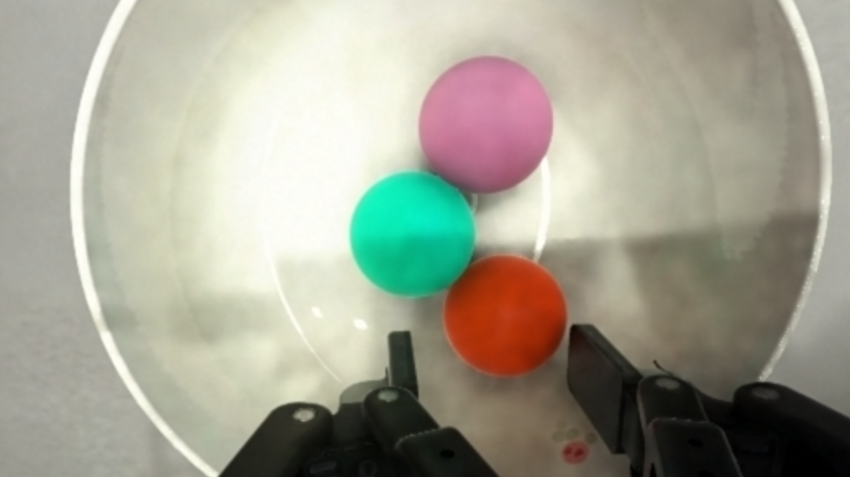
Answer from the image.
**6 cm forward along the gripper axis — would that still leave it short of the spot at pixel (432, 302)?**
No

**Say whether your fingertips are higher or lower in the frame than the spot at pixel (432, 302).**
The fingertips are lower in the frame.

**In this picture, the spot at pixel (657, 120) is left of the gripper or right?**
The spot at pixel (657, 120)? right.

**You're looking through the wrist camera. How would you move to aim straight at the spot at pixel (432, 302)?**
Move 1.5 cm to the left and 0.5 cm up.

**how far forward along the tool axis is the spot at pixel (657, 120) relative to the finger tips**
Roughly 1.1 cm.

